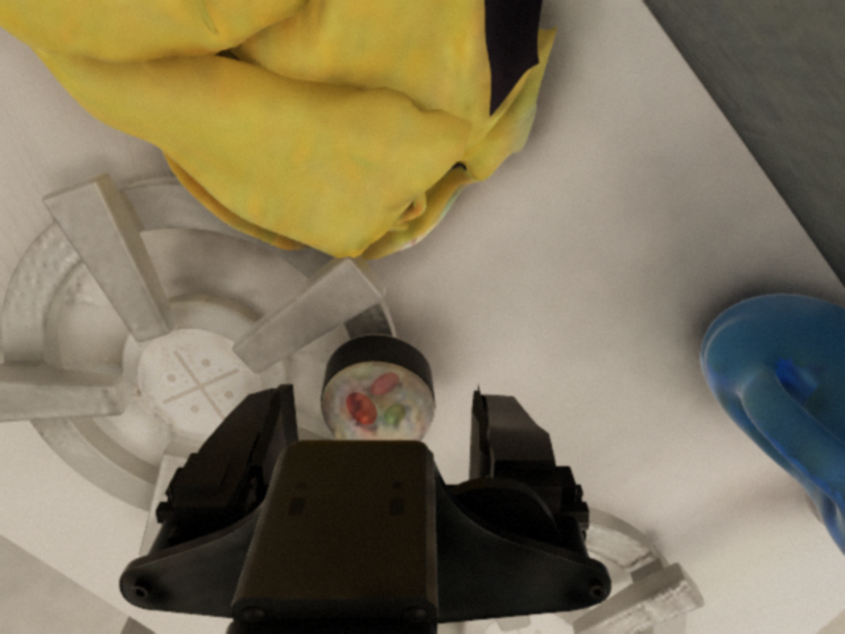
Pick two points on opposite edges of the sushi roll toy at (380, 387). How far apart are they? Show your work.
Physical span ~ 3.2 cm
Endpoints: (322, 386), (432, 388)
Span in the image = sqrt((432 - 322)**2 + (388 - 386)**2) = 110 px
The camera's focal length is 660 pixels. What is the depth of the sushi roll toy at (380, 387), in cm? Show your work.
Distance from the camera = focal length * physical span / span in the image = 660 * 3.2 / 110 = 19.2 cm
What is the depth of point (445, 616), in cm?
13.9
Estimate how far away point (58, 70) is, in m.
0.157
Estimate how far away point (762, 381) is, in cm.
17.0
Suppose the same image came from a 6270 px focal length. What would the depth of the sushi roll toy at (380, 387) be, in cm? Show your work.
Distance from the camera = focal length * physical span / span in the image = 6270 * 3.2 / 110 = 182.4 cm
